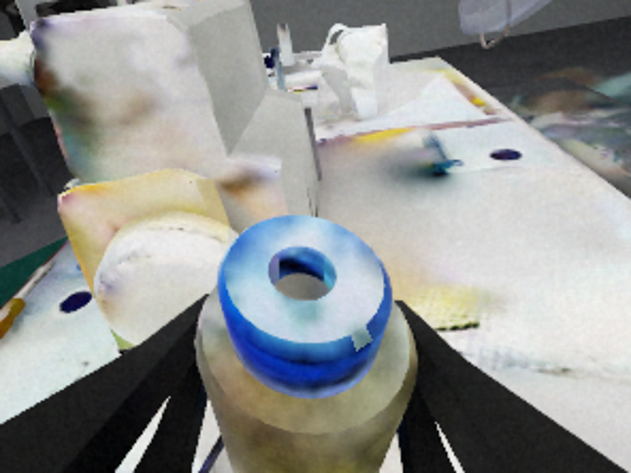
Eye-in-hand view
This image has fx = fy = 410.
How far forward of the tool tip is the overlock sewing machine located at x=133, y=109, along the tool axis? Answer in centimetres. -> 14.1 cm
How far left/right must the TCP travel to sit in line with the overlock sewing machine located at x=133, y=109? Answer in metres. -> left by 0.101 m
